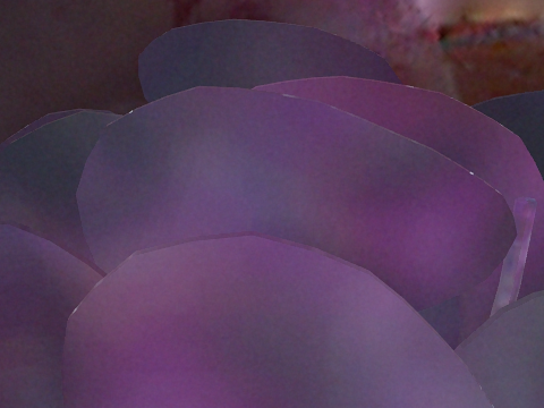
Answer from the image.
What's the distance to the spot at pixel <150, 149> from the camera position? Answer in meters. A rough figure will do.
Around 0.12 meters.
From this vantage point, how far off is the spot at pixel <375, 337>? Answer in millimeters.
Around 86 millimeters.
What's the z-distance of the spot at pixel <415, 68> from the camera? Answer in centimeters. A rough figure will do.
Around 18 centimeters.
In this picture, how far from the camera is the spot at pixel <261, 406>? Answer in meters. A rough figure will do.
Around 0.09 meters.
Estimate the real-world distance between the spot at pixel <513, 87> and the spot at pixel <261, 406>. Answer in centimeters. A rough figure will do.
Around 11 centimeters.
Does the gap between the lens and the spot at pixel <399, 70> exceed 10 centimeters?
Yes.
